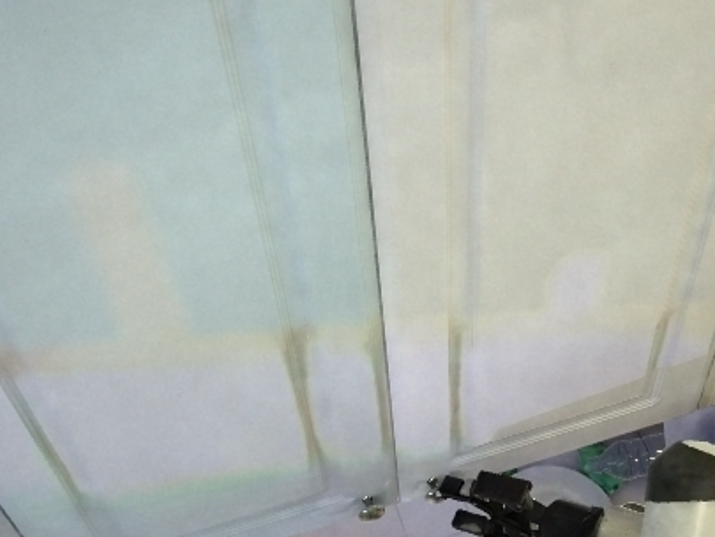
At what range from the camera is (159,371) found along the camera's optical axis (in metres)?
0.83

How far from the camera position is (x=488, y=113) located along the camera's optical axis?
2.342 feet

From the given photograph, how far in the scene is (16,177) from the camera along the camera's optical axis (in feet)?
2.10

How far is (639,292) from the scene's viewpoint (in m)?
0.95

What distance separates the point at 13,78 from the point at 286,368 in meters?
0.39

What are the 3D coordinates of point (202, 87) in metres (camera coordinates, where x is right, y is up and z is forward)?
(-0.101, 0.118, 0.627)

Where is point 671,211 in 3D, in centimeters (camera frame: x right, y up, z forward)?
(28.5, 5.2, 86.6)

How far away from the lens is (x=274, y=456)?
3.217 ft

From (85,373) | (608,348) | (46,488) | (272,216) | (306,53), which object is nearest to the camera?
(306,53)

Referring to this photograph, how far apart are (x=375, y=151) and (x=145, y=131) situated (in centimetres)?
17.1

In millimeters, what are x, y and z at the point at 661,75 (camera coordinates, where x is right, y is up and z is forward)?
(236, 150, 734)

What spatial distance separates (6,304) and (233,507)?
403 mm

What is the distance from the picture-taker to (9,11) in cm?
55.1

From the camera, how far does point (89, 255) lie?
709 mm

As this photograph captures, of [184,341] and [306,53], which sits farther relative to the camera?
[184,341]

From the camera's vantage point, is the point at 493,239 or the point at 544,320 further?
the point at 544,320

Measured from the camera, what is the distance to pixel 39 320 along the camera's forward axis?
0.74m

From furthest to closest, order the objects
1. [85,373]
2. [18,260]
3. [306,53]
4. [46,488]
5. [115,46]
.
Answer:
1. [46,488]
2. [85,373]
3. [18,260]
4. [306,53]
5. [115,46]

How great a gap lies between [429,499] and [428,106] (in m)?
0.55

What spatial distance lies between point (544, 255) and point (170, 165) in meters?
0.36

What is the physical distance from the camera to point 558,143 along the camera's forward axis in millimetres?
759

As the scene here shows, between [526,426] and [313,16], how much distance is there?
619 millimetres

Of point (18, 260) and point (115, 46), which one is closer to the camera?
point (115, 46)
